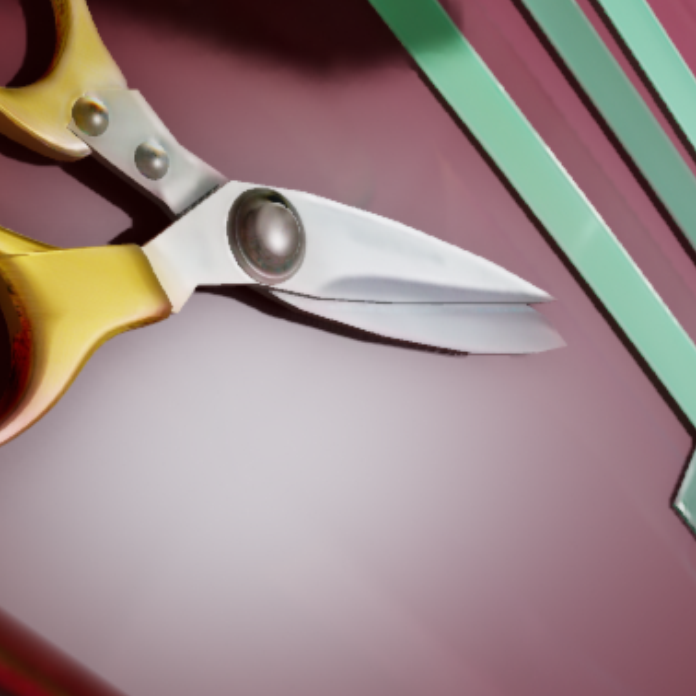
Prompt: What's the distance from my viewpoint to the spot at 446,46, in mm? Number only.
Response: 242

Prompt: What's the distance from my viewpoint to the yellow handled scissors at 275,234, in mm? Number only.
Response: 194

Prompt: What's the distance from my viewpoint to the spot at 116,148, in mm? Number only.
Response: 183

